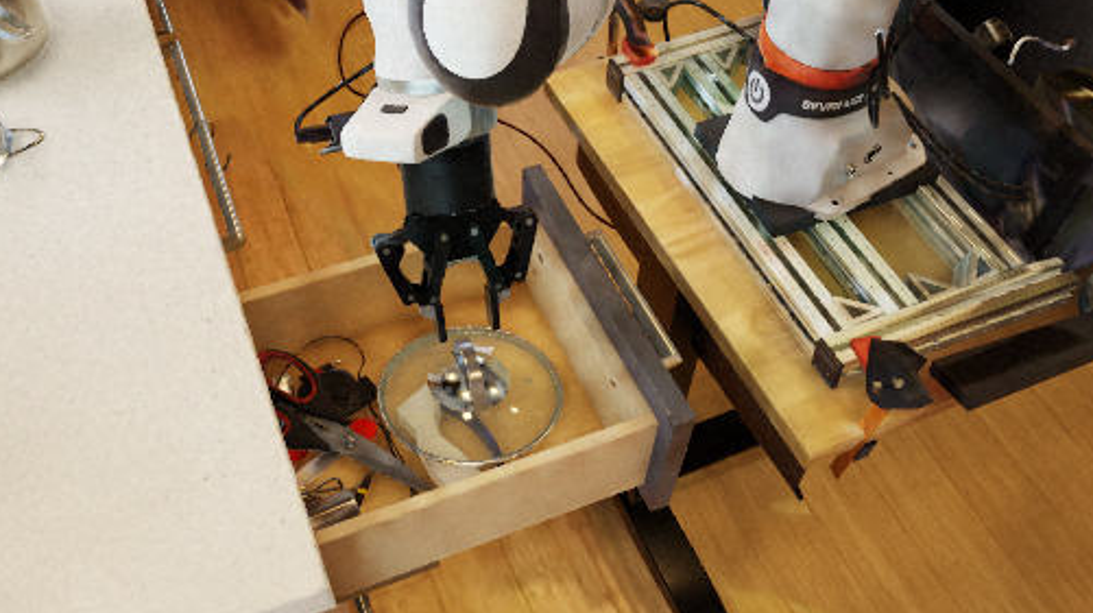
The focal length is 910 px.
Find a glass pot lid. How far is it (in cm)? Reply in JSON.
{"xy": [502, 393], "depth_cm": 83.0}
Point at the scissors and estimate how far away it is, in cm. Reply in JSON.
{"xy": [371, 454], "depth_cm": 81.6}
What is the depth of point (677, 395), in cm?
73.0
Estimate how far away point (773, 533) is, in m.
1.628
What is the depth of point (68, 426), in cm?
66.8
